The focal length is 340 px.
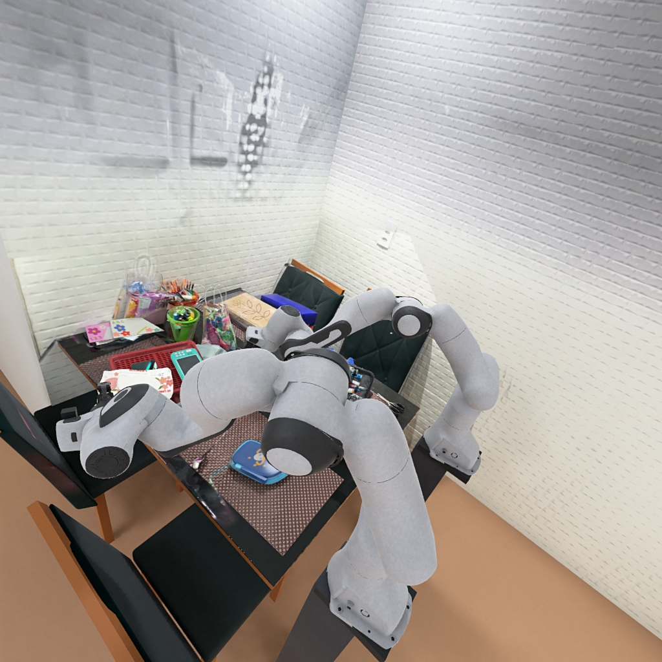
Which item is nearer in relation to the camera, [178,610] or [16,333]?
[178,610]

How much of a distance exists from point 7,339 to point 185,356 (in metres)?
1.075

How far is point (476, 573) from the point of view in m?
1.752

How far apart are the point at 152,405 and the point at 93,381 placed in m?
0.711

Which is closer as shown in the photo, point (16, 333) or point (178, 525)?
point (178, 525)

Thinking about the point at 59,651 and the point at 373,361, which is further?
the point at 373,361

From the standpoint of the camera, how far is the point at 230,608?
1.040 metres

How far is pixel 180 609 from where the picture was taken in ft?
3.319

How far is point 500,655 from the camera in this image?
4.893ft

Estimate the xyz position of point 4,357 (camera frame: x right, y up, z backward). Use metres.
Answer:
(-1.757, -0.144, -1.844)

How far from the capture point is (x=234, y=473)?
3.446 feet

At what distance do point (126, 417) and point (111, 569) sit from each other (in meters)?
0.454

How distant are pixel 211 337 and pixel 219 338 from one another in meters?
0.032

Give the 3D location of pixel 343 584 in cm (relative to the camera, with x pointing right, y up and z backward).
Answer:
(2.9, -58.0, -78.4)

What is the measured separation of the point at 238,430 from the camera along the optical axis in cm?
118.3

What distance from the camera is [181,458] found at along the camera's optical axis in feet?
3.453

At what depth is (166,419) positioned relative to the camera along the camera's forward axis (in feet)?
2.296
